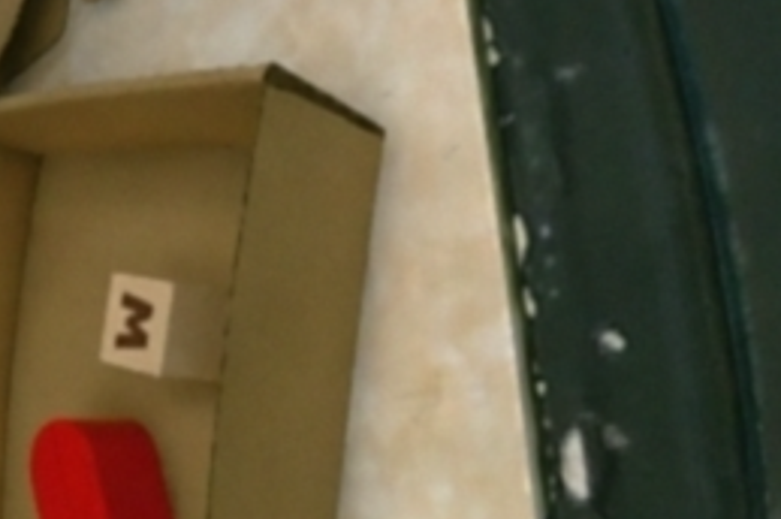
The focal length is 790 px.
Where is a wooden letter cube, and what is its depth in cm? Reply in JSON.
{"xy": [167, 324], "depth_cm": 23.1}
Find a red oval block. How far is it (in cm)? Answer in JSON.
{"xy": [79, 466], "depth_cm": 24.0}
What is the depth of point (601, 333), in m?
0.211
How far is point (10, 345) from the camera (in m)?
0.309
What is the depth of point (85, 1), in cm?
31.0
